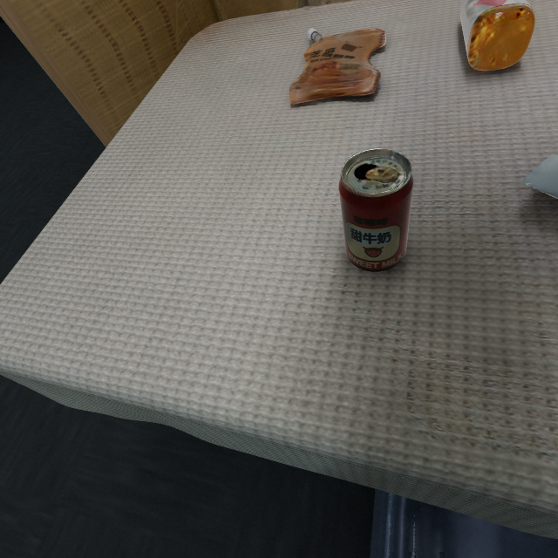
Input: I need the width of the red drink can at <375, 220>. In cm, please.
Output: Roughly 5.0 cm.
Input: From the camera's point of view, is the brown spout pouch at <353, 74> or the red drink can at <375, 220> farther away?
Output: The brown spout pouch.
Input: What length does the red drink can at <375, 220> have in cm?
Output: Roughly 9.8 cm.
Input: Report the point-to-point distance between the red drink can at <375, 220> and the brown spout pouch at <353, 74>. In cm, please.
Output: Roughly 32.0 cm.
